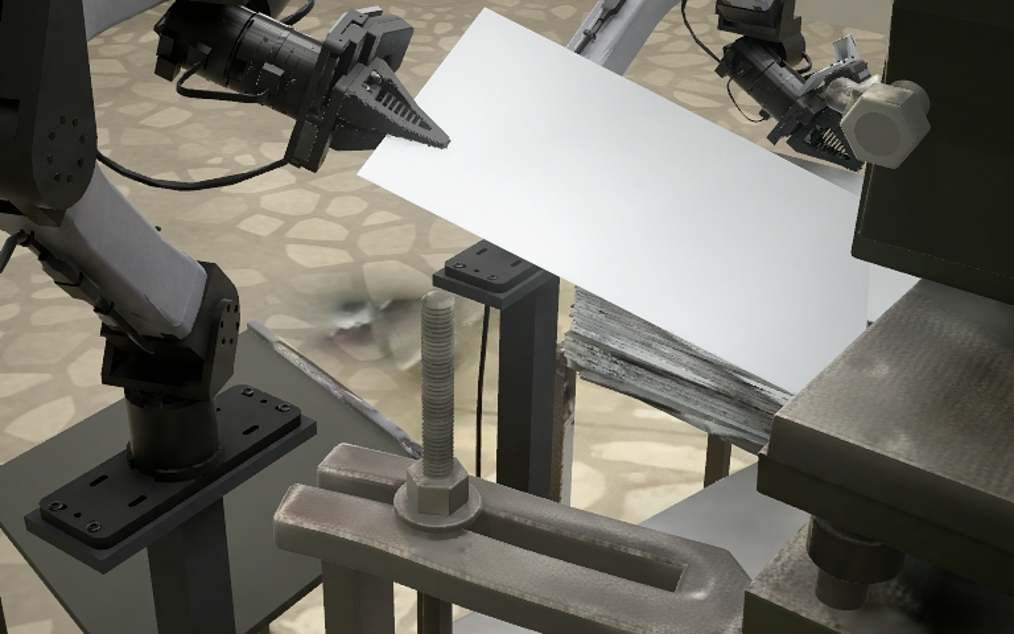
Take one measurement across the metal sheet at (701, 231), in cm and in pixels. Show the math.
True size ≈ 36.8 cm
Opposite edges: (421, 91), (867, 315)
Size in the image = √((867 - 421)² + (315 - 91)²) = 499 px
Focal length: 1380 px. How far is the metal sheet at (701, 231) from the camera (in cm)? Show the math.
Depth = focal length × true size / size in the image = 1380 × 36.8 / 499 = 101.8 cm
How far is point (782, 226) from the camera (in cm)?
107.2
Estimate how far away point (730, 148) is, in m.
1.14
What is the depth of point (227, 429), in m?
1.03
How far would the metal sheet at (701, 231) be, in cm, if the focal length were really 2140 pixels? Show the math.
Depth = focal length × true size / size in the image = 2140 × 36.8 / 499 = 157.8 cm
